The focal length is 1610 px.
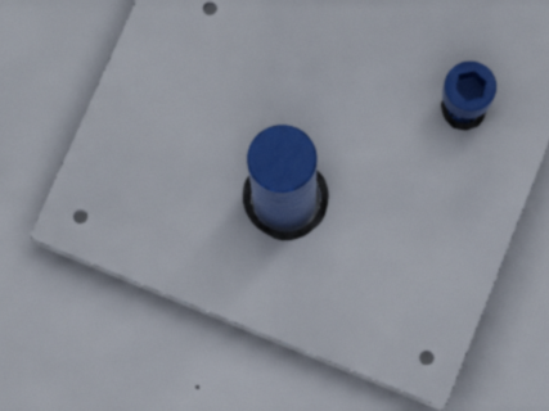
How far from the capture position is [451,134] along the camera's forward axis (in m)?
0.392

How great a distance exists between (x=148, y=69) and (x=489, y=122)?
0.278 ft

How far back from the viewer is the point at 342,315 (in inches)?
15.08

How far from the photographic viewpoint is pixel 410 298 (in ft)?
1.258

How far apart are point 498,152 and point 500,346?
47 mm

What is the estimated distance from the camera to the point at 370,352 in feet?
1.250

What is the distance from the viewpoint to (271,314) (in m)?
0.383

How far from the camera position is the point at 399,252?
0.386 meters

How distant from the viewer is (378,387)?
388 millimetres

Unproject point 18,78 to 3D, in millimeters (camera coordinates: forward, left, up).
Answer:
(405, 65, 32)

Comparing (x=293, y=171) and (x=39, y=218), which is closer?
(x=293, y=171)

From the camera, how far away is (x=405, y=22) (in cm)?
39.8

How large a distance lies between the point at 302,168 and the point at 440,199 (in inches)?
2.00

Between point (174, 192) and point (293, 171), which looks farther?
point (174, 192)

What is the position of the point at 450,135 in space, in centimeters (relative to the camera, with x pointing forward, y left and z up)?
(39.2, -4.3, 1.7)

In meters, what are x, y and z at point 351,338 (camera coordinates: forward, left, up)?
(0.382, -0.018, -0.032)

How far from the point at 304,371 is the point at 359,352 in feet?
0.053

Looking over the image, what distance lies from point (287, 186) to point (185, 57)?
62 millimetres

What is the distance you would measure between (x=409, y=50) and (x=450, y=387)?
8.3 cm

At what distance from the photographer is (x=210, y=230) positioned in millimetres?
388
